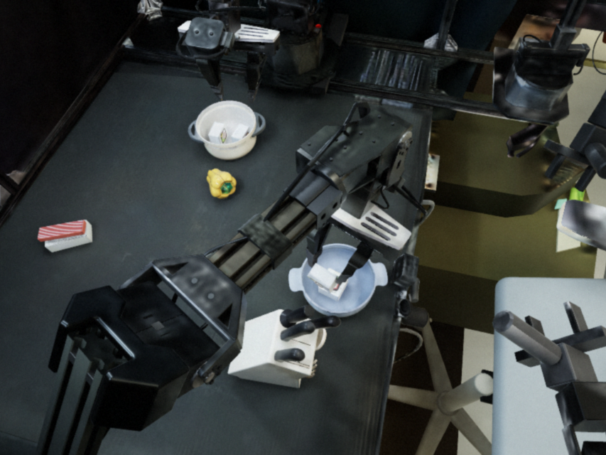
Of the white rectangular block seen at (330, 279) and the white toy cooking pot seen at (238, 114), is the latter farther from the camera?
yes
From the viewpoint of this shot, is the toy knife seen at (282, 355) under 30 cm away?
no
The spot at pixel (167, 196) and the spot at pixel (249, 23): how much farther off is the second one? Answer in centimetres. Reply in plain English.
24.0 cm behind.
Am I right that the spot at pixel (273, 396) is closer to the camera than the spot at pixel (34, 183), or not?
yes
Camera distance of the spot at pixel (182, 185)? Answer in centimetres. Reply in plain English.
I'd estimate 81.5 cm.
